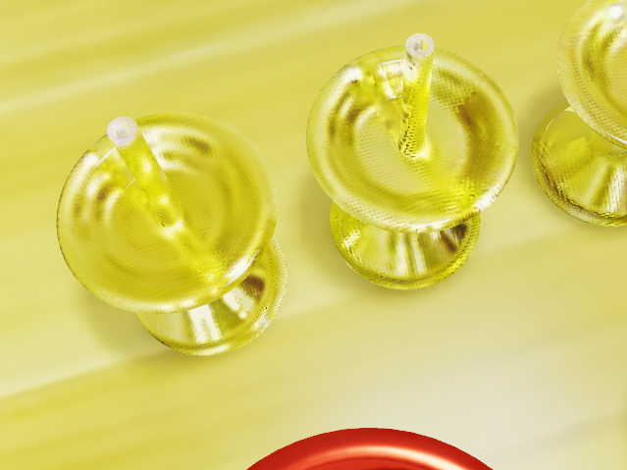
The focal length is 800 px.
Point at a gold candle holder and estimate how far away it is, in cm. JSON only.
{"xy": [207, 229], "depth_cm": 27.1}
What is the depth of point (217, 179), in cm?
27.8
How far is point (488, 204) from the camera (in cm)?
26.7
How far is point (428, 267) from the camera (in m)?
0.33
